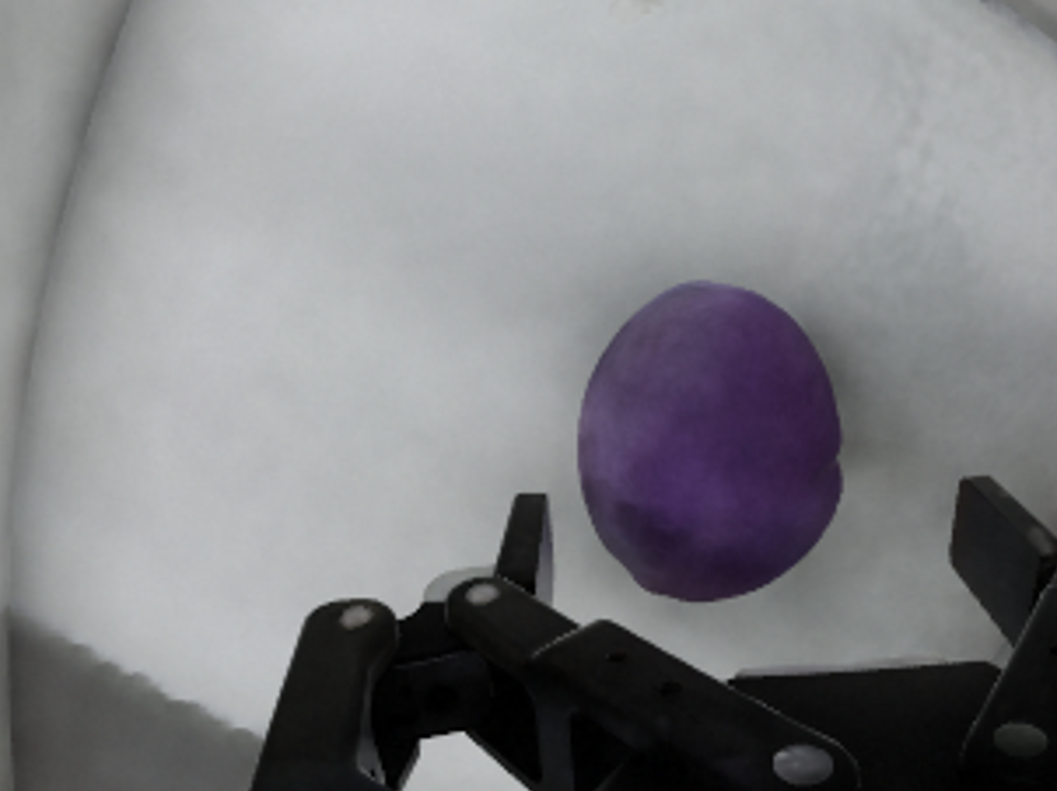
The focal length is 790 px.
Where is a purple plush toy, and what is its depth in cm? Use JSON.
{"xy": [740, 407], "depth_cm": 17.3}
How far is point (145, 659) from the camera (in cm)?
26.4
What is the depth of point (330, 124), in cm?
20.3
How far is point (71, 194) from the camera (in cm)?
20.4
